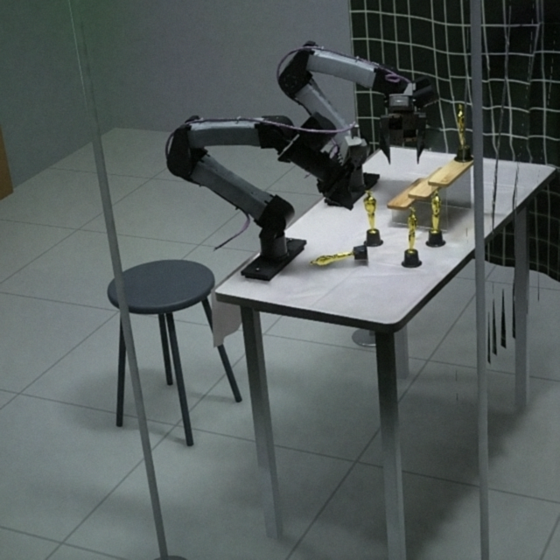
What's the camera's distance to point 537,383? Round it.
3.8 metres
Does point 288,360 fall at a range of less than 2 metres from the camera? Answer yes or no.
No
How far is the stool at 177,292 from where the picture was taken? Round it.
3.5 metres
Determine the distance from point 530,350 to the gold trophy at 360,251. Round it.
1.2 metres
how far away is the gold trophy at 360,251 from the camera in this shot
Round it.
2.9 metres
Please report the distance between the lens and point 530,350. Round it.
3.9 metres
